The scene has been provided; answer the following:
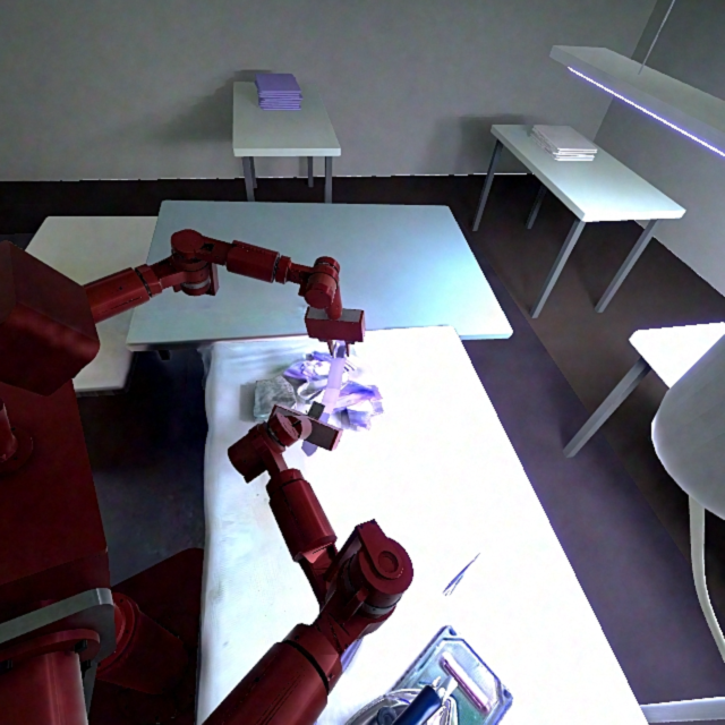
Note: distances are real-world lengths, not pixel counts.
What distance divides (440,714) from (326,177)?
2.55 meters

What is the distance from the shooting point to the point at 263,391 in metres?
1.13

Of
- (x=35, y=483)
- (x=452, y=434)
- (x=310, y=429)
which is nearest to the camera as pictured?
(x=35, y=483)

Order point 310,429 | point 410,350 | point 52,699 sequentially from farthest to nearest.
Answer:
point 410,350 > point 310,429 > point 52,699

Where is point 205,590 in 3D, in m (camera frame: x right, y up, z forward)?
(-0.311, -0.453, 0.829)

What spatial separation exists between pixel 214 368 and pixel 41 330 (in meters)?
0.91

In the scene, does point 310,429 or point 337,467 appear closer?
point 310,429

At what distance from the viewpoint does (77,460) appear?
0.45m

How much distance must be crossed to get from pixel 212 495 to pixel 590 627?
2.747ft

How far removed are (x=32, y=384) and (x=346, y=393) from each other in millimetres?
847

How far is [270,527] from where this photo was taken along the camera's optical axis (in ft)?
3.01

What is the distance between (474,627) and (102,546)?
0.72 m

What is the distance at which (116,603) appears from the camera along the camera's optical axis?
0.84m

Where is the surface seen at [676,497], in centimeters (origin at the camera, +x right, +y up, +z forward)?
(143.1, -61.6, 190.4)

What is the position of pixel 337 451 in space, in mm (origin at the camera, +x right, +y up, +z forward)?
(-64, -224, 1054)

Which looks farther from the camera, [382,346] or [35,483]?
[382,346]

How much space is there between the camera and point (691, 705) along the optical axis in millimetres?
684

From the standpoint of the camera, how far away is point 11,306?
300 mm

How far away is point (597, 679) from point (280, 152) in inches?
99.16

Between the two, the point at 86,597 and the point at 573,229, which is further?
the point at 573,229

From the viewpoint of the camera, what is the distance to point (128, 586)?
1291mm

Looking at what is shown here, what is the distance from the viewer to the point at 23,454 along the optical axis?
0.42m

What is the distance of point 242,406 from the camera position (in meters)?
1.12
